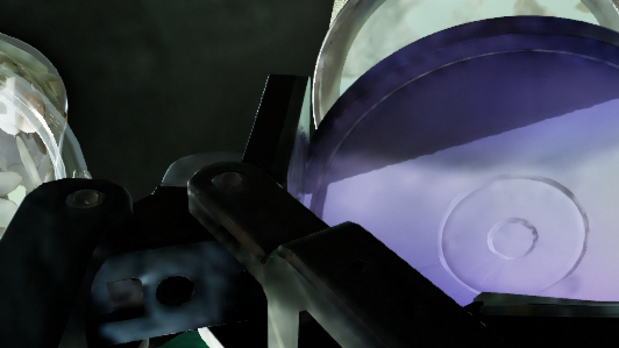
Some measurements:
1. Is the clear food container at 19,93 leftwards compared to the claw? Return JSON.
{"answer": true}
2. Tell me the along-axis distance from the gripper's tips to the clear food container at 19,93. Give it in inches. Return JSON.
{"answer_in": 1.7}
